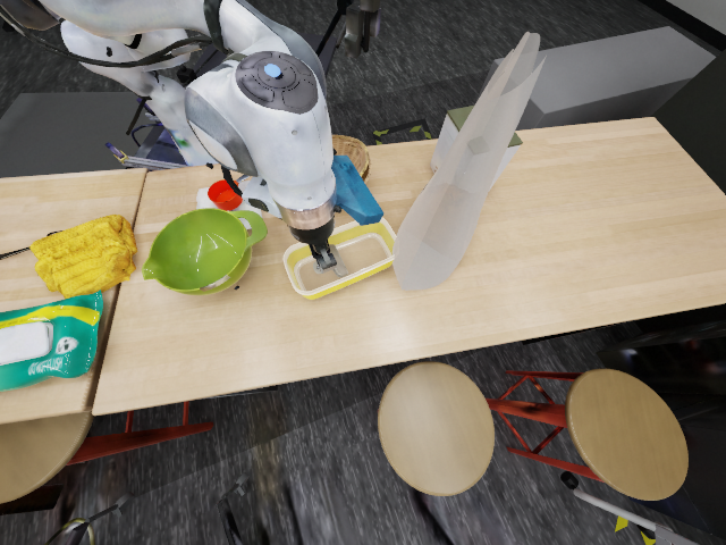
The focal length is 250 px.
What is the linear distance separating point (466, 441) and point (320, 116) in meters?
0.855

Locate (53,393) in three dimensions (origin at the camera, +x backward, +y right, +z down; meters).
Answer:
(-0.474, -0.578, 0.226)

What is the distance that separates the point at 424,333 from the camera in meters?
0.531

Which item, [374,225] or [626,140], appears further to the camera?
[626,140]

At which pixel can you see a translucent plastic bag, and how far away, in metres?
(481, 149), 0.227 metres

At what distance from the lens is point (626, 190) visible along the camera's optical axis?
0.695m

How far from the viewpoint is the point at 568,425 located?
2.503 feet

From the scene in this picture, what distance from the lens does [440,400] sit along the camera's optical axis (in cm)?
75.8

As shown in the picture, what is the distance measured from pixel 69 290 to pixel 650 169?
1.483m

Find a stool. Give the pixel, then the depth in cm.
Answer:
(439, 459), 69.9 cm

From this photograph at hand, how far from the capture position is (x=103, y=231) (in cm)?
55.0

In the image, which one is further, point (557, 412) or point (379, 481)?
point (379, 481)

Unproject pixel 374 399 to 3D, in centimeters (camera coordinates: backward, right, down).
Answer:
(-135.0, 6.4, 67.4)

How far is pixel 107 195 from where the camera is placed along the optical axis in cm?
65.5

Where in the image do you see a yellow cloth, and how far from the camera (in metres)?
(69,263), 0.540 metres

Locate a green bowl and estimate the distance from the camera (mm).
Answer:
(212, 237), 590 mm

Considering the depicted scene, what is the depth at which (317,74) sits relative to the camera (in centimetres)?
31.1

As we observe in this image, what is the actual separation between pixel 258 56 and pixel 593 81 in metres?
1.840

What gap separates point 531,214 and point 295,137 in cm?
65.6

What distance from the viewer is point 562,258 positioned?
1.992 feet

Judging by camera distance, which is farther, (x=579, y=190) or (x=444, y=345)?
(x=579, y=190)
